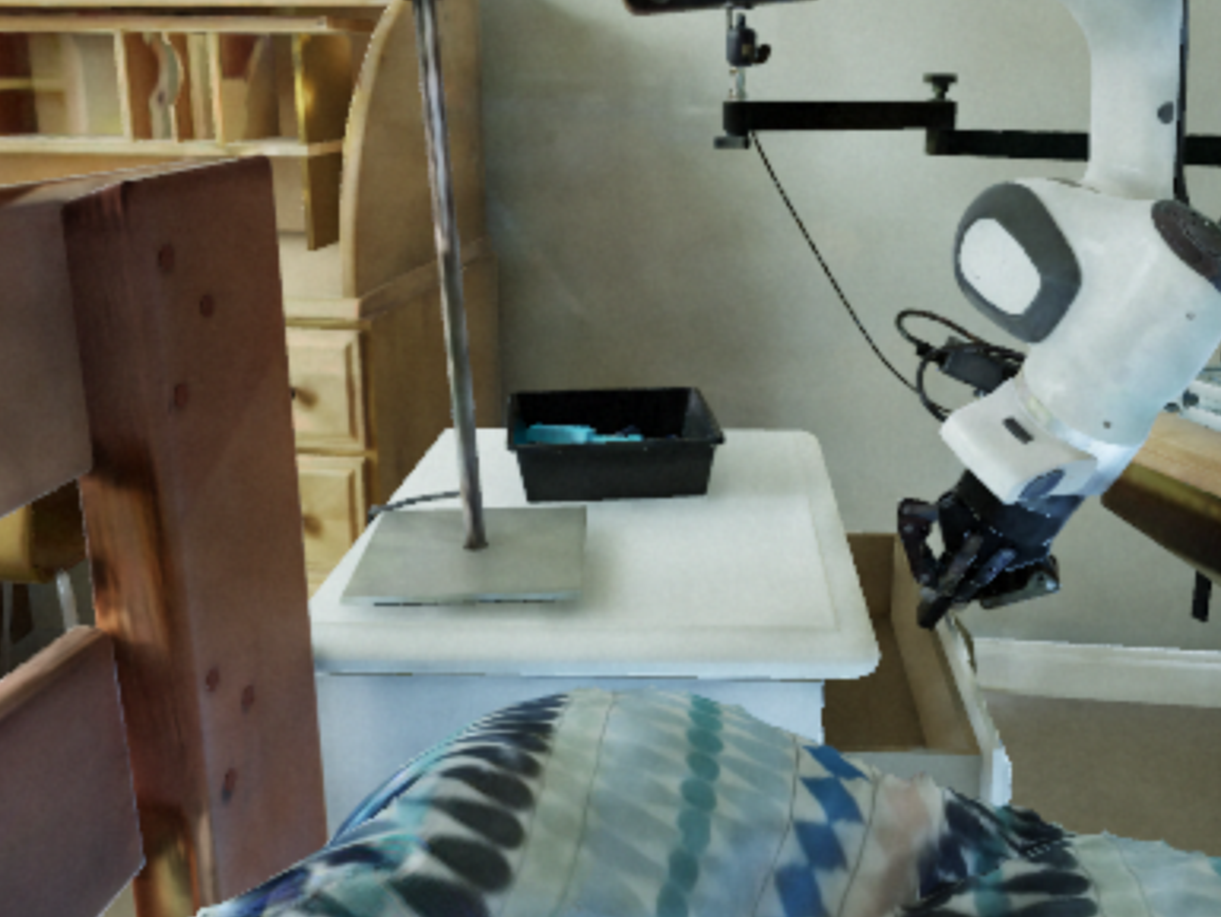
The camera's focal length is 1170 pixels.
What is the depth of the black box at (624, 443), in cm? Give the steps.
Actual size ≈ 16.9 cm
Endpoints: (505, 448), (726, 440)
Apparent size = √((726 - 505)² + (448 - 440)²) = 221 px
Depth = focal length × actual size / apparent size = 1170 × 16.9 / 221 = 89.5 cm
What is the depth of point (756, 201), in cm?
186.1
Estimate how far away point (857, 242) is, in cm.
185.8
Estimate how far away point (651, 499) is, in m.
0.921
